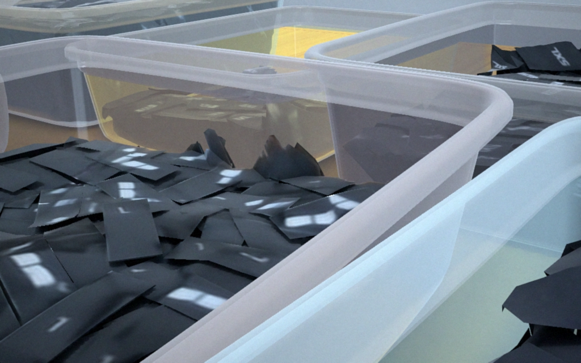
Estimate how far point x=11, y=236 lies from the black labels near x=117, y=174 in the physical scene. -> 5.4 cm
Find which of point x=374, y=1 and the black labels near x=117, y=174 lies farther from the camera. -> point x=374, y=1
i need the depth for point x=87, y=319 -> 11.8 cm
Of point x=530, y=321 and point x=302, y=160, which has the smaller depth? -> point x=530, y=321
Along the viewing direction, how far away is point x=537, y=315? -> 9.8 cm
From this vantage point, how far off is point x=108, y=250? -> 14.3 cm
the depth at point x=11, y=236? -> 15.1 cm
